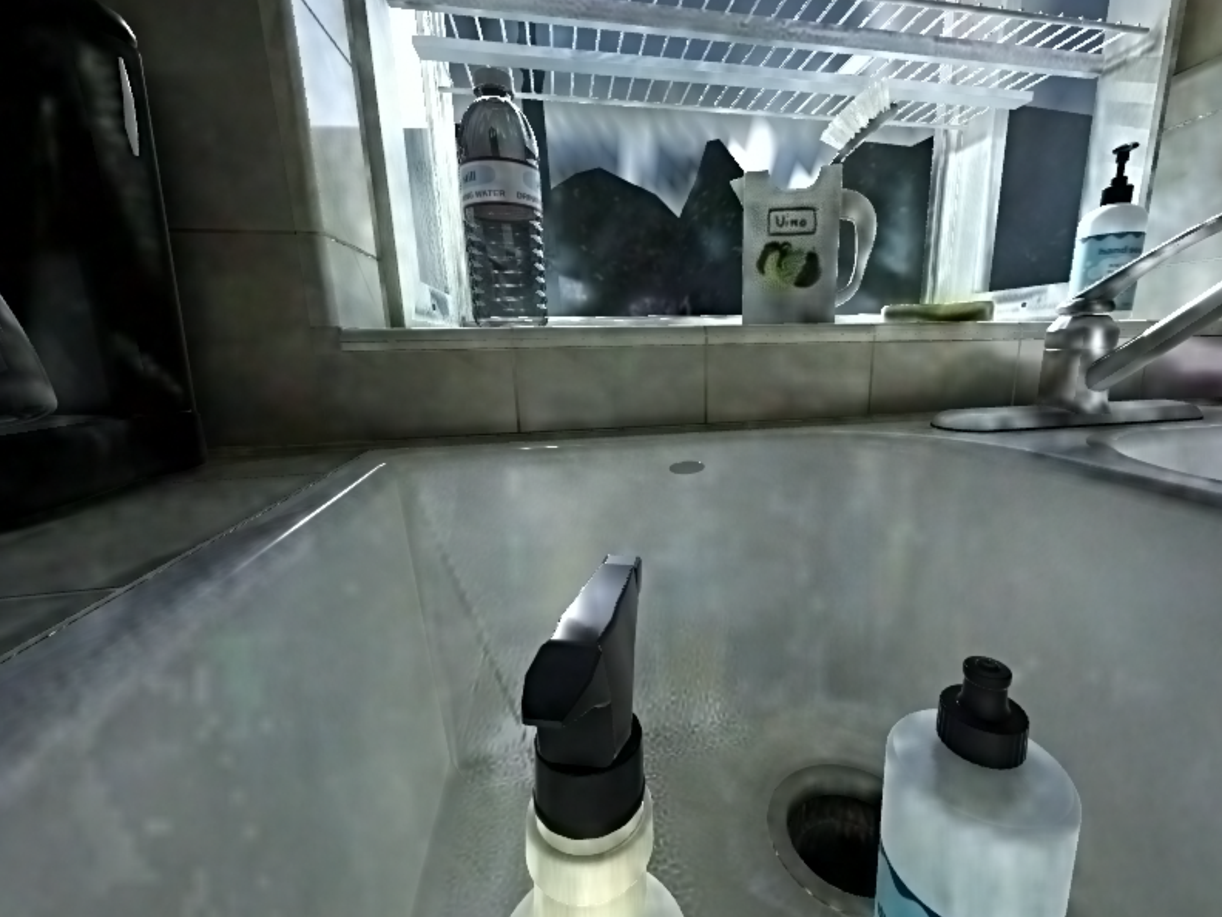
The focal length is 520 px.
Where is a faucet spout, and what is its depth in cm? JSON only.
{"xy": [1128, 358], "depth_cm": 38.9}
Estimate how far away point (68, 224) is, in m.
0.270
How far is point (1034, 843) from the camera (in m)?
0.158
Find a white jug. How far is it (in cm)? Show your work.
Location: (776, 227)
Endpoints: (744, 251), (874, 240)
Apparent size = sqrt((874 - 744)^2 + (251 - 240)^2) = 130 px
Real size: about 15.7 cm
Distance from the camera = focal length * real size / apparent size = 520 * 15.7 / 130 = 62.8 cm
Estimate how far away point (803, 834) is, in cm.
38.5
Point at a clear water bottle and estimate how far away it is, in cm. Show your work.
Location: (514, 230)
Endpoints: (463, 209), (541, 203)
Apparent size = sqrt((541 - 463)^2 + (209 - 203)^2) = 78 px
Real size: about 6.1 cm
Distance from the camera = focal length * real size / apparent size = 520 * 6.1 / 78 = 40.7 cm
